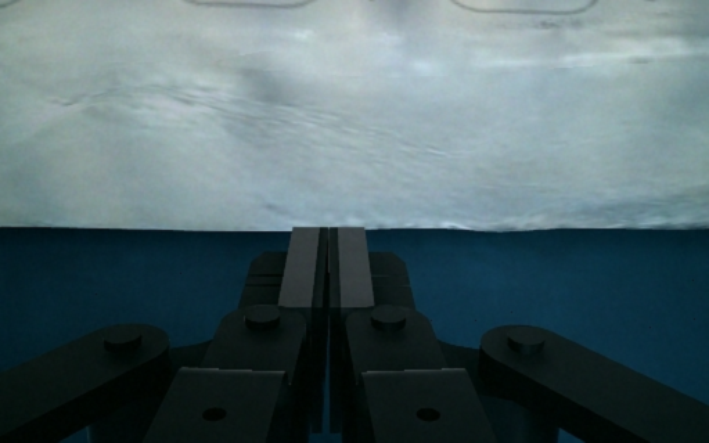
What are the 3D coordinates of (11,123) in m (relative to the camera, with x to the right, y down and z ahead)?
(-0.077, -0.022, 0.188)

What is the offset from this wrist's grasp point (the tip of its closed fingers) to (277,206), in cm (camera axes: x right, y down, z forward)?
(-1.6, -1.7, 7.2)

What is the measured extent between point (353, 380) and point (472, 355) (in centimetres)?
2.2

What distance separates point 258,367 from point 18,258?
0.15 m

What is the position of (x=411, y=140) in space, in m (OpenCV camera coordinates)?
(0.013, -0.018, 0.187)

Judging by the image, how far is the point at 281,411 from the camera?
94 millimetres

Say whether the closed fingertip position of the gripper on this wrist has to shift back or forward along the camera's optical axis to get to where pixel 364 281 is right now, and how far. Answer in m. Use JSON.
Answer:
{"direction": "back", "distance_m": 0.023}

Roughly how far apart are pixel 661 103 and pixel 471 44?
0.04m

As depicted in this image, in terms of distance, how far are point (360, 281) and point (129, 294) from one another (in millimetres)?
117

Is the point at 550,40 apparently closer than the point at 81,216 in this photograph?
Yes

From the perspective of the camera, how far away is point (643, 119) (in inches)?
7.02

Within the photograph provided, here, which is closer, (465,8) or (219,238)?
(465,8)

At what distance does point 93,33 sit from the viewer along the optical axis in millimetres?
171

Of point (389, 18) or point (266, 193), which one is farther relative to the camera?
point (266, 193)

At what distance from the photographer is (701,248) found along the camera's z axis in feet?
0.79

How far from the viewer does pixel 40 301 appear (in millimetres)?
229

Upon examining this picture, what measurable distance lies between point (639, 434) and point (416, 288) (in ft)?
0.46

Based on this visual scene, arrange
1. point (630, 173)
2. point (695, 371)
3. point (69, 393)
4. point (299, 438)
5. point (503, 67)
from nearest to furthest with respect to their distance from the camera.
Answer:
point (69, 393), point (299, 438), point (503, 67), point (630, 173), point (695, 371)

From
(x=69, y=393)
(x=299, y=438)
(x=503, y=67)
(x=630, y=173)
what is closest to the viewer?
(x=69, y=393)

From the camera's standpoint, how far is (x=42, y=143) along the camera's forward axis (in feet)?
0.68

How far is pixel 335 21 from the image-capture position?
171mm

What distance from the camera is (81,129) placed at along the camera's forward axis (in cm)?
20.4

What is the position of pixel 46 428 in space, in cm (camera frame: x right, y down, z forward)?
(-3.5, 2.4, 9.6)

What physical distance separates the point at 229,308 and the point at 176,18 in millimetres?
87

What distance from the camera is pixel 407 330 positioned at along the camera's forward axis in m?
0.12

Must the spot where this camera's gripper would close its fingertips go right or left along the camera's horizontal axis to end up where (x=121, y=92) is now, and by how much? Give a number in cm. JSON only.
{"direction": "left", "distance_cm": 4.7}

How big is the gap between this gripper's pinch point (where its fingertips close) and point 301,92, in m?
0.04
